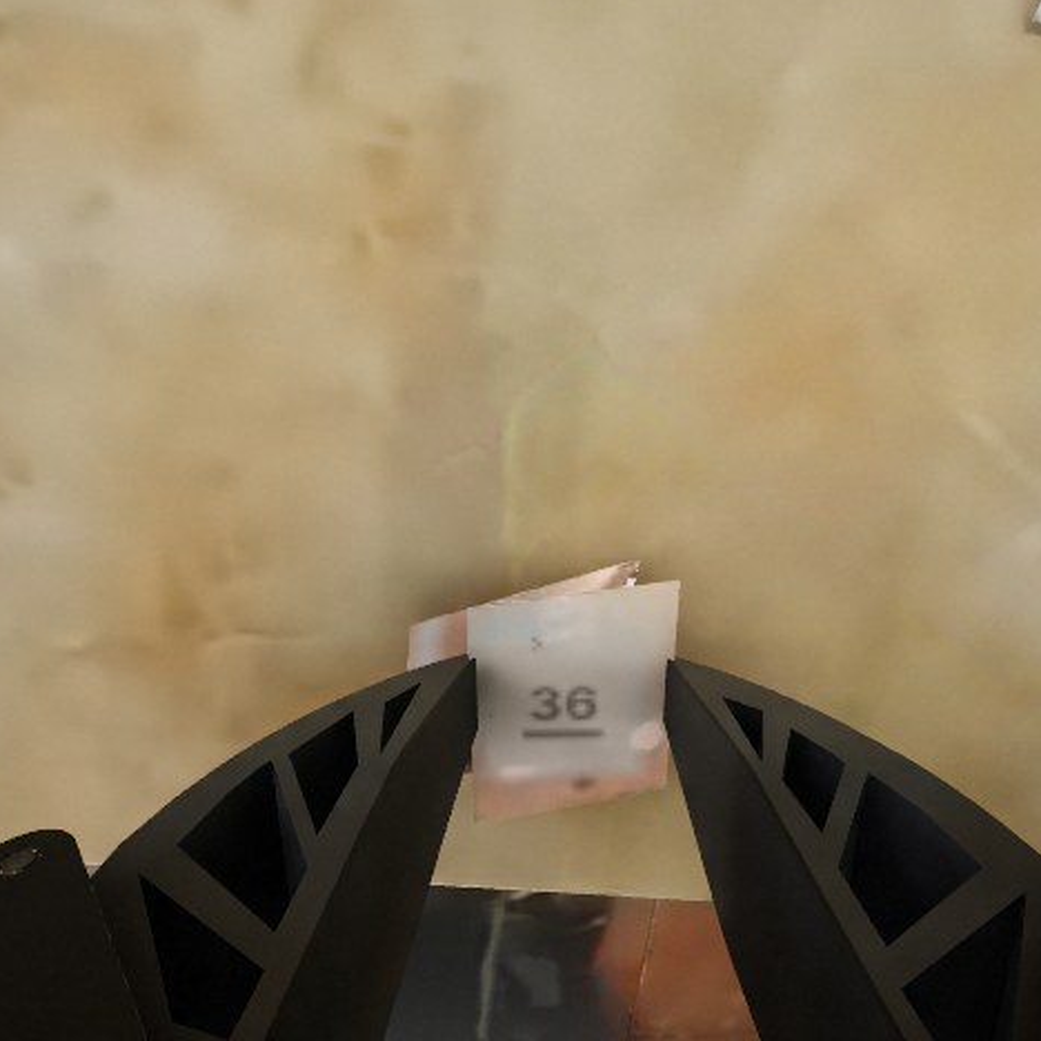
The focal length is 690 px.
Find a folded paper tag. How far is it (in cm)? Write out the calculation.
Pixel: (534, 690)
Edges: (478, 705), (664, 698)
Apparent size = √((664 − 478)² + (705 − 698)²) = 186 px
True size ≈ 3.0 cm
Depth = focal length × true size ÷ apparent size = 690 × 3.0 ÷ 186 = 11.1 cm
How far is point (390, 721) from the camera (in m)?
0.094
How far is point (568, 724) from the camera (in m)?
0.114
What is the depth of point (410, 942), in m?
0.081
